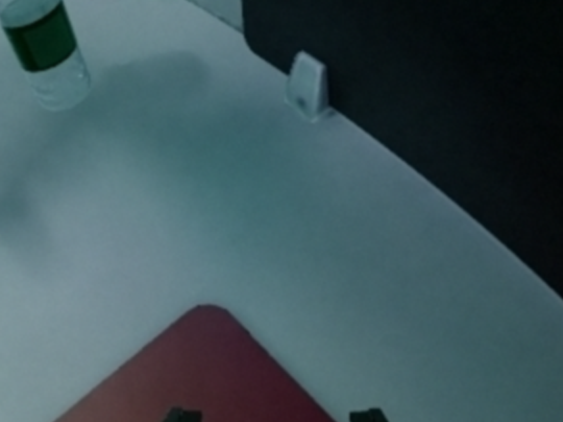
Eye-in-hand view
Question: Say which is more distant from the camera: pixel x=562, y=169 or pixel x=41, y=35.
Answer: pixel x=41, y=35

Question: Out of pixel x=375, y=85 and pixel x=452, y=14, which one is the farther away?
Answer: pixel x=375, y=85

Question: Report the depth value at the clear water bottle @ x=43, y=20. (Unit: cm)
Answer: 35.9 cm

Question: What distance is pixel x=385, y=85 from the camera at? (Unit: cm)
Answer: 36.1 cm

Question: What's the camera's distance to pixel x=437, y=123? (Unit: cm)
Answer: 34.4 cm

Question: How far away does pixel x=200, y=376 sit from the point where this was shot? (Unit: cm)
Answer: 31.7 cm

